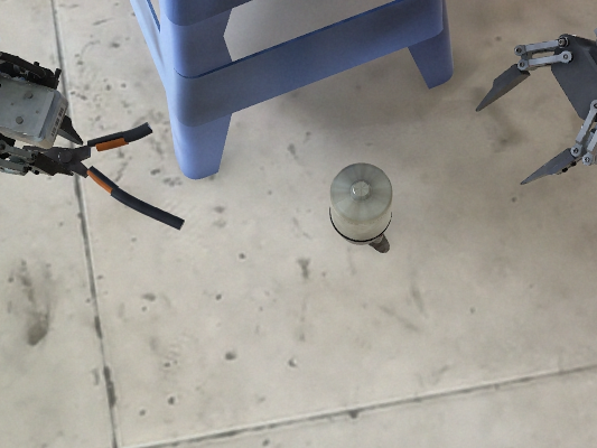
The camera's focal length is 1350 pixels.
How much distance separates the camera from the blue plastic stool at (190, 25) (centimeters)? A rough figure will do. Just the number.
111
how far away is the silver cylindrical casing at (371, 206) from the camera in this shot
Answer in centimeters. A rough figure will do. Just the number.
123
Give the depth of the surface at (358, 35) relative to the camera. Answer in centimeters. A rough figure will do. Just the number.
122
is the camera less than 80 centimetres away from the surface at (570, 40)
no
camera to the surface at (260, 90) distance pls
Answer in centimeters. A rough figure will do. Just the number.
124
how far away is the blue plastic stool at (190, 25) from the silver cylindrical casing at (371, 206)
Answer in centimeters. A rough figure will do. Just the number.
25
